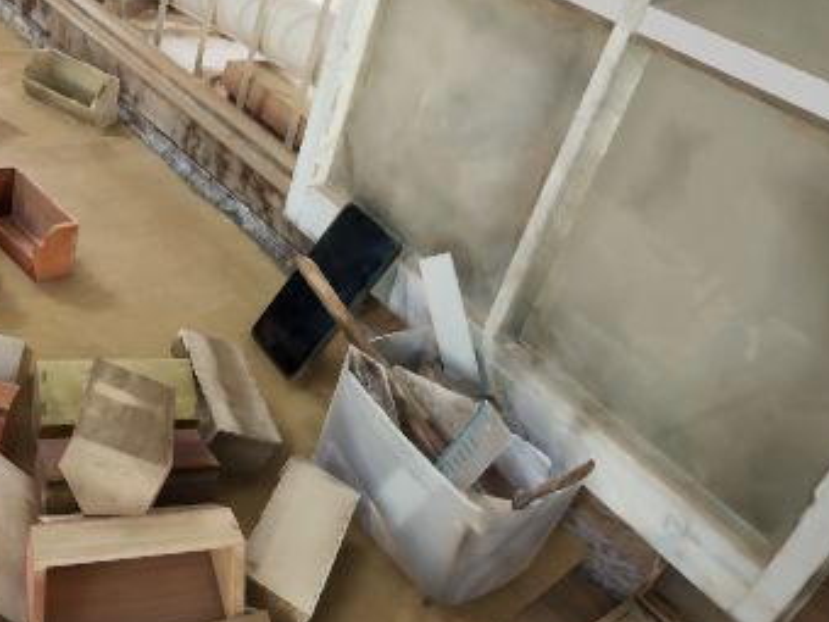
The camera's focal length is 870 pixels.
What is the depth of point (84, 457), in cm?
52.2
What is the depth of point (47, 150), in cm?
106.7
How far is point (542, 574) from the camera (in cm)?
69.2
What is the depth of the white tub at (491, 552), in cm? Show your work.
Actual size: about 18.5 cm
Edge pixels: (319, 435), (535, 551)
Size in pixels = sqrt((535 - 319)^2 + (551 - 435)^2) = 245 px
Depth = focal length * actual size / size in pixels = 870 * 18.5 / 245 = 65.7 cm
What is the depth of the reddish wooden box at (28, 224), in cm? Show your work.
Actual size: about 6.9 cm
Edge pixels: (3, 250), (54, 200)
Size in pixels = sqrt((54 - 3)^2 + (250 - 200)^2) = 71 px
Depth = focal length * actual size / size in pixels = 870 * 6.9 / 71 = 84.5 cm
